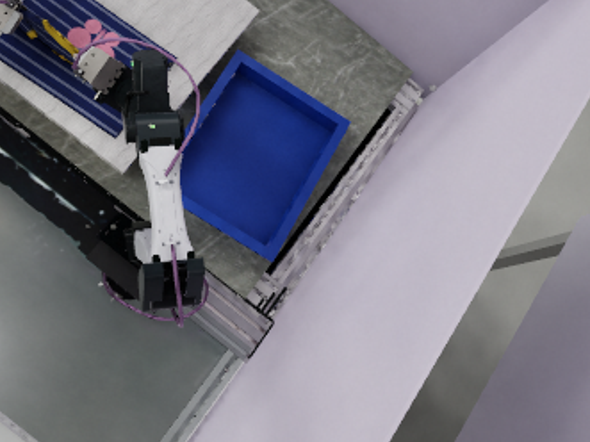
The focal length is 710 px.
Estimate the camera's range to the tub located at (x=223, y=184). [metres] 1.54 m
Camera distance of the board located at (x=193, y=32)? [metres] 1.49 m
The point at (x=141, y=79) vs the point at (x=339, y=252), which is nearer the lens? the point at (x=141, y=79)
farther from camera: the point at (x=533, y=79) or the point at (x=141, y=24)? the point at (x=141, y=24)
The point at (x=132, y=157) — depth? [metres] 1.40 m
